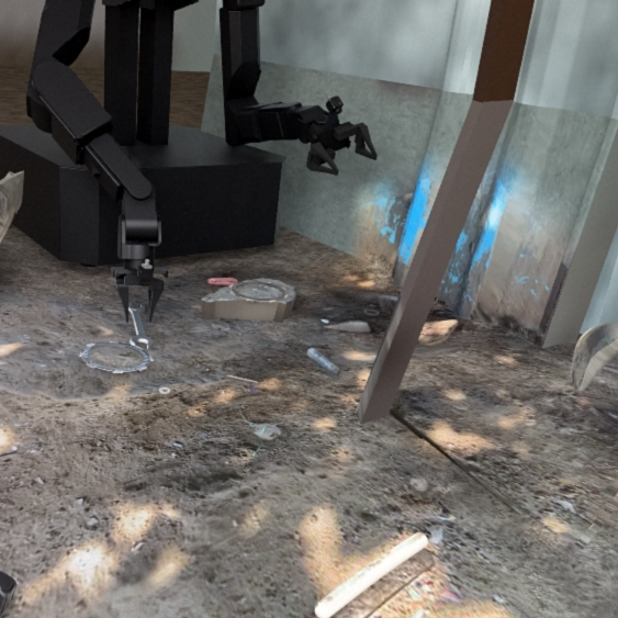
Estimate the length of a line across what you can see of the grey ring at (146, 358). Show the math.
True size ≈ 11.9 cm
Opposite edges: (82, 357), (152, 357)
Size in pixels = 152 - 82 = 70 px
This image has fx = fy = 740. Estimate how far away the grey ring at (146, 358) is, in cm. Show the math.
Depth = focal length × true size / size in pixels = 740 × 11.9 / 70 = 125.8 cm
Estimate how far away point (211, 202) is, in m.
1.73
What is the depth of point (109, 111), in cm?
184.2
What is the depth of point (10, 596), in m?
0.74
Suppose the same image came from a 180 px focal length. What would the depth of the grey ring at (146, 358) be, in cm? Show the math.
Depth = focal length × true size / size in pixels = 180 × 11.9 / 70 = 30.6 cm
